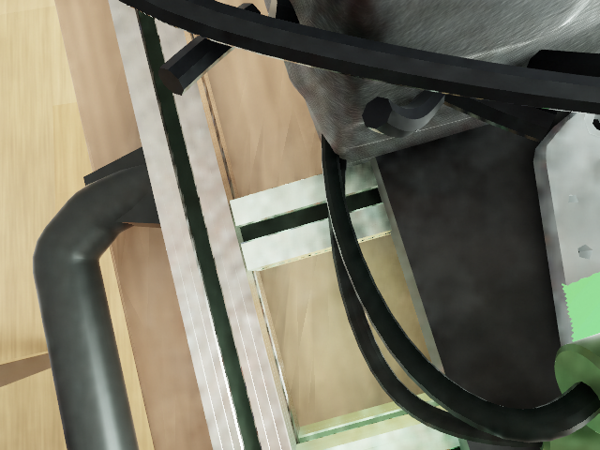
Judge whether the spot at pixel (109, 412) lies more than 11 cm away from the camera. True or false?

True

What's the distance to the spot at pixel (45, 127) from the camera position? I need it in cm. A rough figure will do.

110 cm

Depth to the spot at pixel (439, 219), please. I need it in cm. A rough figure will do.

18 cm

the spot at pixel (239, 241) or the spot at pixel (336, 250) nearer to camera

The spot at pixel (336, 250)

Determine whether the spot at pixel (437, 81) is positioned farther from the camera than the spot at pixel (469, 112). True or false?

False

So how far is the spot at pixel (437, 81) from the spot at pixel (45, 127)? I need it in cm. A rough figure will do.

129 cm

